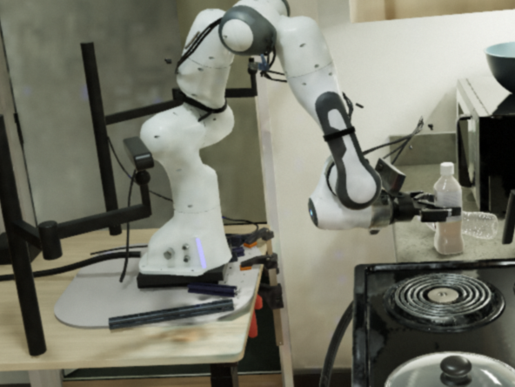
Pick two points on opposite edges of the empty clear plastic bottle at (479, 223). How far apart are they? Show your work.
True span ≈ 6.1 cm
Endpoints: (478, 237), (480, 212)
Span in the image = sqrt((480 - 478)^2 + (237 - 212)^2) = 25 px
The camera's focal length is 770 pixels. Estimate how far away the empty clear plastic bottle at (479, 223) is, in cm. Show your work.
Distance from the camera = focal length * true span / span in the image = 770 * 6.1 / 25 = 187.9 cm
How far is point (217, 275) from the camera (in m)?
1.81
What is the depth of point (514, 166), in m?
1.97
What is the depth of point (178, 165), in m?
1.75
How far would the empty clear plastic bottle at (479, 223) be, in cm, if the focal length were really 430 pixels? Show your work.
Distance from the camera = focal length * true span / span in the image = 430 * 6.1 / 25 = 104.9 cm
